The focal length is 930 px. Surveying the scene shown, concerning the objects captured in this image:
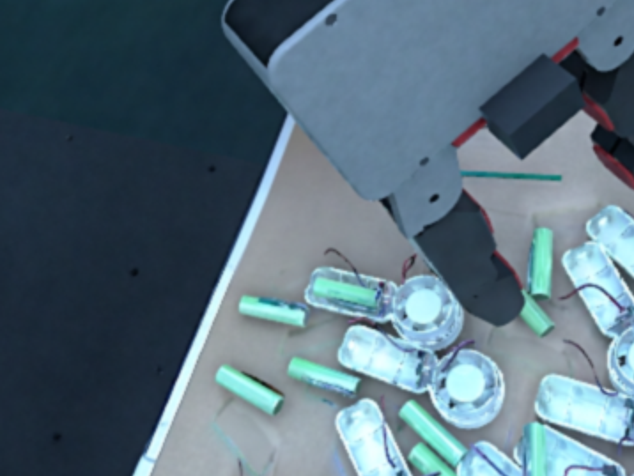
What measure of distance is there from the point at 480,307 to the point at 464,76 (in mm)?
187

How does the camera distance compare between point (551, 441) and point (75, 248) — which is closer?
point (551, 441)

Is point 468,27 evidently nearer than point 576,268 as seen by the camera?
Yes

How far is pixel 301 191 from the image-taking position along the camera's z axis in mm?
714

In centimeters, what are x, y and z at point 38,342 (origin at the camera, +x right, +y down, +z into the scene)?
(-30.1, 11.1, 103.5)

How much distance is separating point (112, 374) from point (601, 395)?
1.869ft

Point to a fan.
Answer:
(378,354)

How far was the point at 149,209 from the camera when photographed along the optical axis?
3.536 ft

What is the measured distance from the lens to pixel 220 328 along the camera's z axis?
67.9cm

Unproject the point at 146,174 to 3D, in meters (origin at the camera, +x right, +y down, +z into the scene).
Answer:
(-0.200, -0.077, 1.101)

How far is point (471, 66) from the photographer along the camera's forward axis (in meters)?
0.400

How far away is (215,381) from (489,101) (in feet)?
1.075

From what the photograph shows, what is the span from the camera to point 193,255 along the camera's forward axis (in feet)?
3.409

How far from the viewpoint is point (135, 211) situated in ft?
3.547

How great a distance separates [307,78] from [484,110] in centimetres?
10.3

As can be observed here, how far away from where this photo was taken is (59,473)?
3.166 feet

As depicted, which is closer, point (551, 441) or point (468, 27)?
point (468, 27)

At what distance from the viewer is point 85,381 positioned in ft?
3.288
